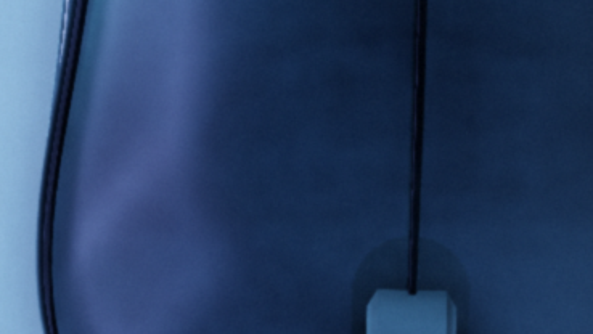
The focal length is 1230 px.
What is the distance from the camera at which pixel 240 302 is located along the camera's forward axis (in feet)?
0.286

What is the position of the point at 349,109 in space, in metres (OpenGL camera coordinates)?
(0.003, 0.004, -0.081)

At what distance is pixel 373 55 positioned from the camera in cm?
8.0

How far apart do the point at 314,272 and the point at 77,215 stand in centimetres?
1.8

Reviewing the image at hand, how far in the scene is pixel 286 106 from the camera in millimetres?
82

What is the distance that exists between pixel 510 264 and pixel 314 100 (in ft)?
0.058

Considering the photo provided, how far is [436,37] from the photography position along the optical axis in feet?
0.261

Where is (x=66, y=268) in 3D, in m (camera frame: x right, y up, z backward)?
(-0.017, -0.008, -0.092)

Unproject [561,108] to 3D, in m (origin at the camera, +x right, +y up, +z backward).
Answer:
(0.017, 0.004, -0.081)

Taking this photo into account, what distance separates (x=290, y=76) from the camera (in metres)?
0.081

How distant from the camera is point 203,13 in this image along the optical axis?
8.2 centimetres

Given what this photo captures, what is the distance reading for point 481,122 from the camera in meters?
0.081

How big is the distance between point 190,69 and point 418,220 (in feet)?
0.060

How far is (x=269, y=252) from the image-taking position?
8.5 cm

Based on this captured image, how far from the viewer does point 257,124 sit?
3.25 inches

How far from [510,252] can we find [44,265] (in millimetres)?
35
